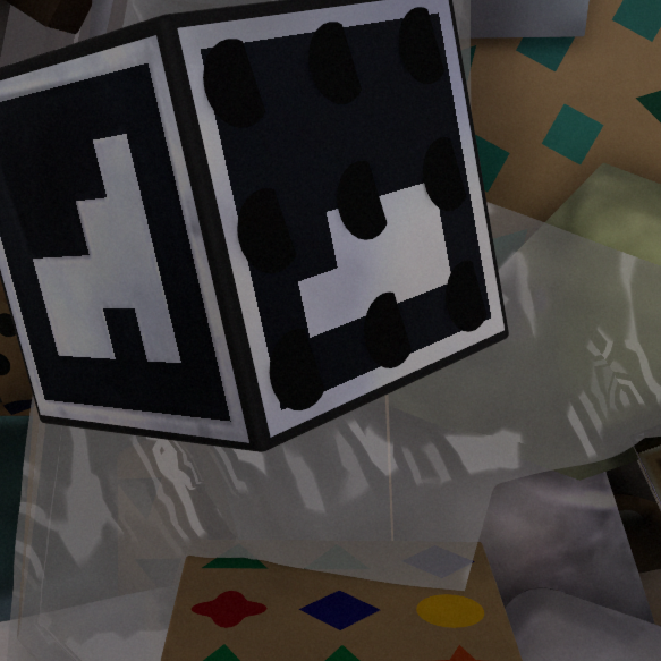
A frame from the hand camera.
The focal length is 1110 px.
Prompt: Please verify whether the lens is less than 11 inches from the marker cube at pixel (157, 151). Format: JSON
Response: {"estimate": true}

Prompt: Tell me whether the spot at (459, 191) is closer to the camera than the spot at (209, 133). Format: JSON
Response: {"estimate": false}

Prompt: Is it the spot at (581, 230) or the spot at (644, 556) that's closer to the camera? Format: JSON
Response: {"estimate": "spot at (581, 230)"}

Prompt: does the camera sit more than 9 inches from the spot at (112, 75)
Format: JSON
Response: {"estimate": false}

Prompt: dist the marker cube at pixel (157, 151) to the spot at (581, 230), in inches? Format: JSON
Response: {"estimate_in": 3.6}

